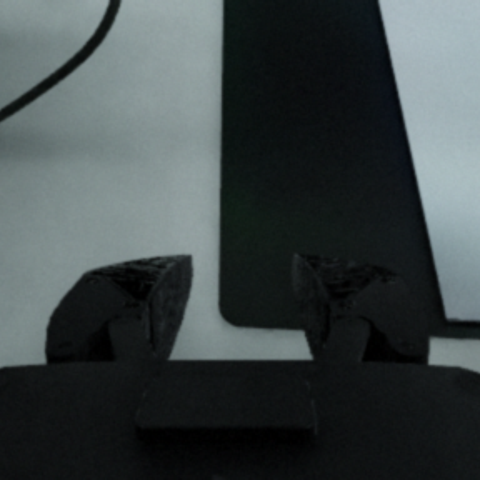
Prompt: If the end effector travels 5.6 cm straight along where it's pointed, does it stop short of the spot at (x=464, y=149)?
Response: Yes.

Prompt: After a 10 cm push forward along its pointing axis, is the end effector still shy of the spot at (x=365, y=257)?
Response: No.

Prompt: If I want the fingers aimed exactly at the spot at (x=464, y=149), how do I shift them without going forward? Answer in a sentence.
Response: In the wrist camera view, aligning the jaws with the spot at (x=464, y=149) takes a move of 12.8 cm right and 3.8 cm up.

Prompt: Checking alignment with the spot at (x=365, y=257): does the arm go left or right? Answer in a sentence.
Response: From the hand's current position, the spot at (x=365, y=257) is to the right.

